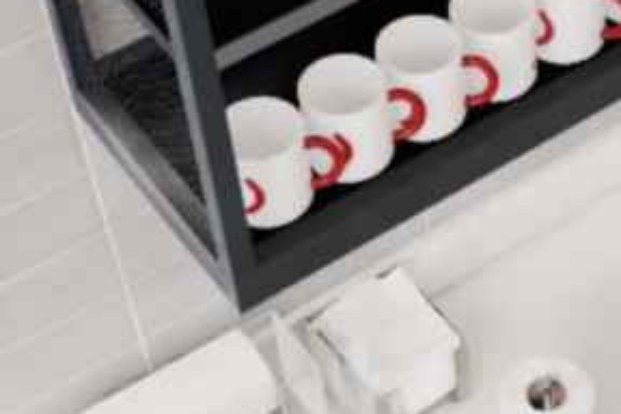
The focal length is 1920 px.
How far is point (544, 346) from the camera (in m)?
2.49
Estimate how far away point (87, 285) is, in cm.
214.1
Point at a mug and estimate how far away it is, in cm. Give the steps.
Pixel: (352, 87)
Endpoints: (304, 72), (392, 151)
Apparent span = √((392 - 304)² + (151 - 72)²) = 118 px
Real span ≈ 11.4 cm
Distance = focal length × real span / apparent span = 1920 × 11.4 / 118 = 185.5 cm
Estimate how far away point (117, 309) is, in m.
2.20
